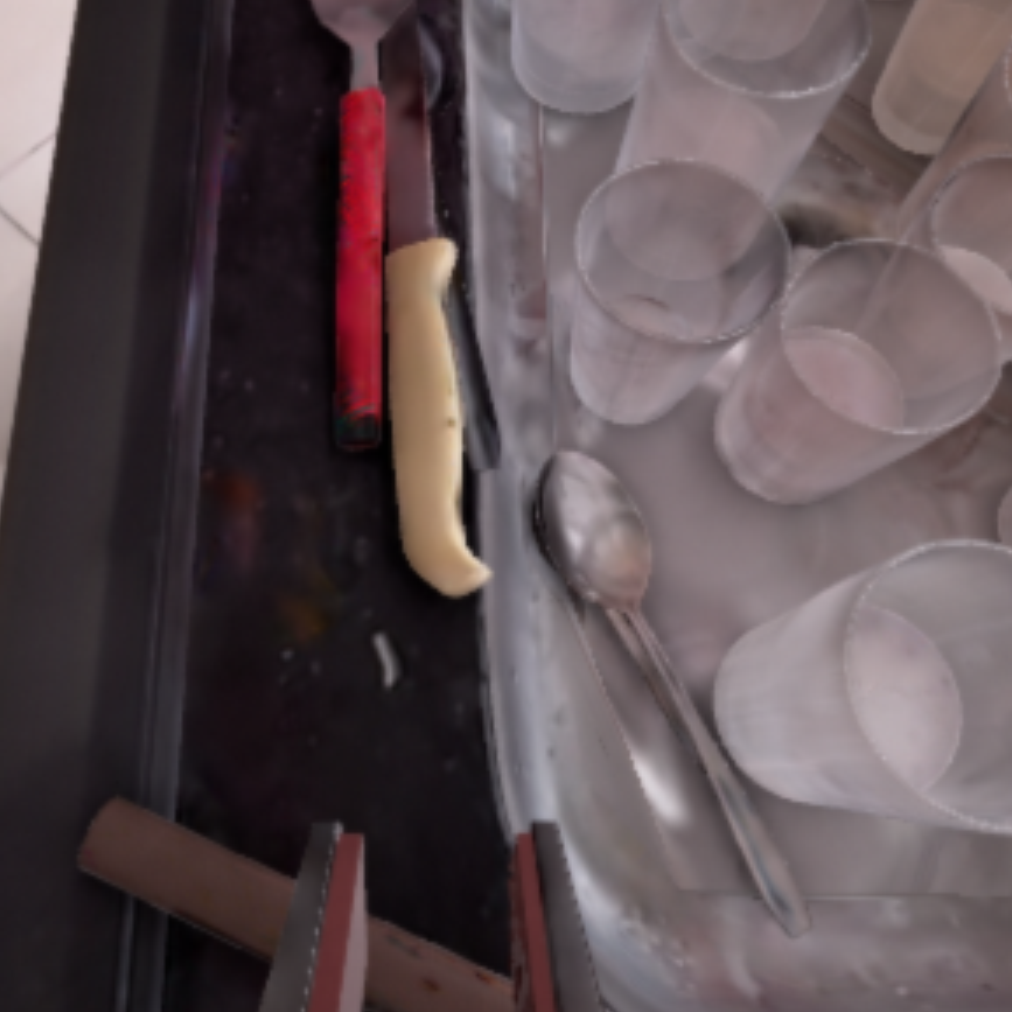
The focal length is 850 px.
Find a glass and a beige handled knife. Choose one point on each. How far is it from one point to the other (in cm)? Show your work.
Glass: at (814, 716), depth ≈ 22.8 cm
Beige handled knife: at (425, 348), depth ≈ 22.5 cm
Difference in the image plane ≈ 14.3 cm
Depth difference = 22.8 − 22.5 = 0.3 cm
Straight-line distance = √(difference in the image plane² + depth difference²) = √(14.3² + 0.3²) = 14.3 cm
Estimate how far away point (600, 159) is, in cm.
40.9
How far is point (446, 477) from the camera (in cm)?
21.5
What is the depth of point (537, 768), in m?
0.310
